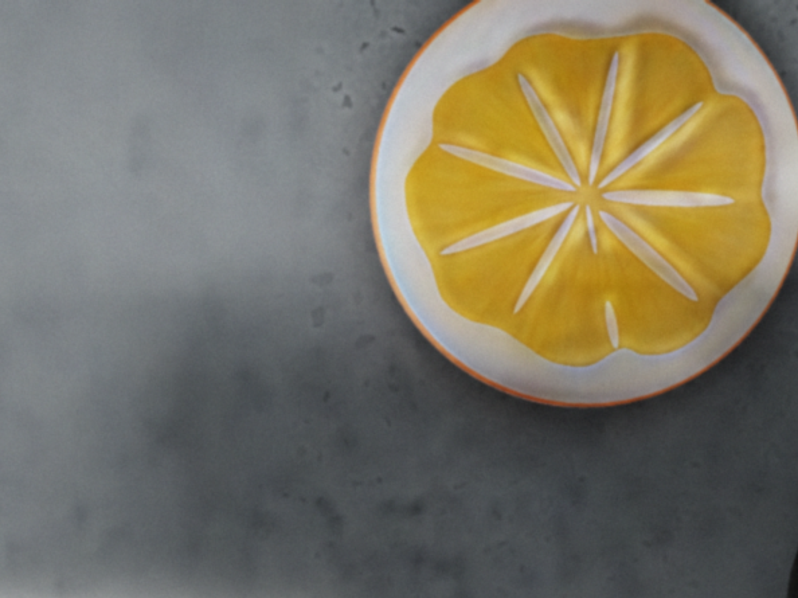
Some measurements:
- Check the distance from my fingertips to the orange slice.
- Approx. 5.8cm
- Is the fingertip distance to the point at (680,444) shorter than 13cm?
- Yes
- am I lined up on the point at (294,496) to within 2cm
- No
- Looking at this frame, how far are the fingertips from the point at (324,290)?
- Approx. 5.3cm
